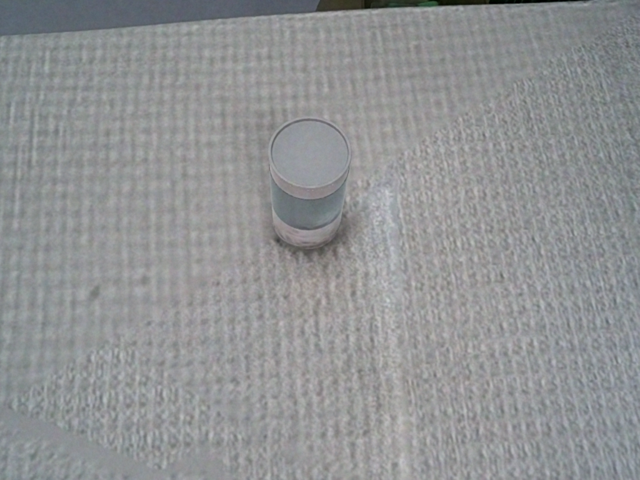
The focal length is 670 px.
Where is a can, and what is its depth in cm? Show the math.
Pixel: (297, 187)
Edges: (270, 182), (346, 182)
Span in the image = 346 - 270 = 76 px
Physical span: about 4.0 cm
Depth = focal length * physical span / span in the image = 670 * 4.0 / 76 = 35.3 cm
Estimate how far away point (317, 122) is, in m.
0.341
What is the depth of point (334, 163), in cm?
33.2
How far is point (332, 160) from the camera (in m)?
0.332
